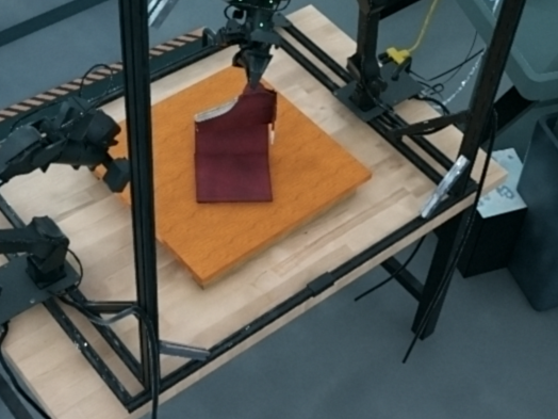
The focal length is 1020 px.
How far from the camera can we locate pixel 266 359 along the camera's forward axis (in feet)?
9.76

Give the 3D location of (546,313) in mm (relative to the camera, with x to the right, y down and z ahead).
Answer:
(829, 323, 3147)

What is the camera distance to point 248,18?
6.976 feet

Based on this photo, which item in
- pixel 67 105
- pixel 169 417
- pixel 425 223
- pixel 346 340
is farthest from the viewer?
pixel 346 340

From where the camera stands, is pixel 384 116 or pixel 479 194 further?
pixel 384 116

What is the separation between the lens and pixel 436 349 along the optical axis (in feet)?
9.96

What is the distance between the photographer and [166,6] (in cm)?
132.1

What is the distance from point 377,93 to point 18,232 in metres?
0.95

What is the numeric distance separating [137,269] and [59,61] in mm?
2143

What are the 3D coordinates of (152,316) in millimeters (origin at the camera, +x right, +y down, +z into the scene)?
(-223, 188, 1823)

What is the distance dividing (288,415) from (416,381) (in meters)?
0.40

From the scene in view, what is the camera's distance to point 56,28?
12.568 ft

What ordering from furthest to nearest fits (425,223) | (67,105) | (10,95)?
(10,95) → (425,223) → (67,105)

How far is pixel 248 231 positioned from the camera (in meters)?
2.21

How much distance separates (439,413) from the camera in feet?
9.51

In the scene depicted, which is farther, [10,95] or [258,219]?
[10,95]

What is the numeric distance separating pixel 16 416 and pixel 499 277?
60.00 inches

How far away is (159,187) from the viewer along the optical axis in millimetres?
2278

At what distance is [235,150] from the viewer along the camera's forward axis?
7.695 feet

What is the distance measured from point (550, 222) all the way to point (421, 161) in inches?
25.16

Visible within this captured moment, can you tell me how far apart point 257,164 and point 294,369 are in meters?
0.85

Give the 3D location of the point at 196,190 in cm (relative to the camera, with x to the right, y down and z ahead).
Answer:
(-18.2, -4.2, 227.0)

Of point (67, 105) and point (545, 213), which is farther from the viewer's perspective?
point (545, 213)
